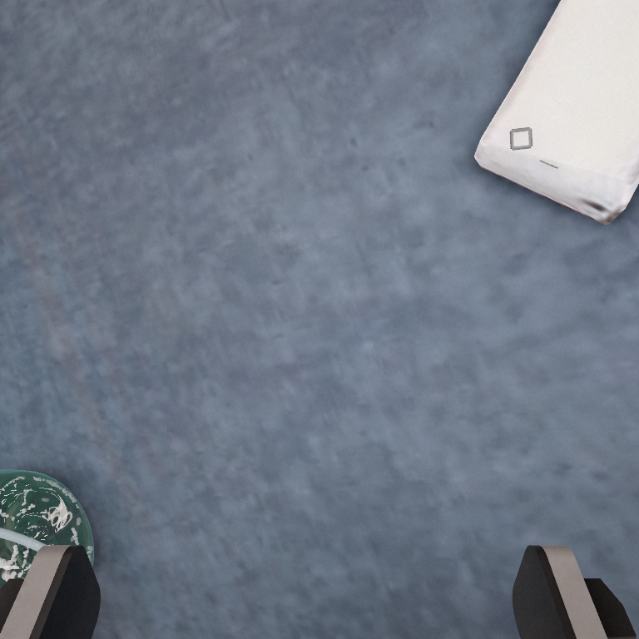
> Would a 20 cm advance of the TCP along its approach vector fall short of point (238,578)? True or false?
False
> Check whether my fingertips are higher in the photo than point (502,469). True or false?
False.
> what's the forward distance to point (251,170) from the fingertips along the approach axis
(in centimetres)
Approximately 18.2 cm.
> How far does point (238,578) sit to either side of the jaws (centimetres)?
About 3.6 cm to the left.
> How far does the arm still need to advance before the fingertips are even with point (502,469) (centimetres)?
Point (502,469): 9.1 cm.
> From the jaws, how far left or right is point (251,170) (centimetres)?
Roughly 2.8 cm to the left.
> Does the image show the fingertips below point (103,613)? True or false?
False.
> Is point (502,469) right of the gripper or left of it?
My answer: right.
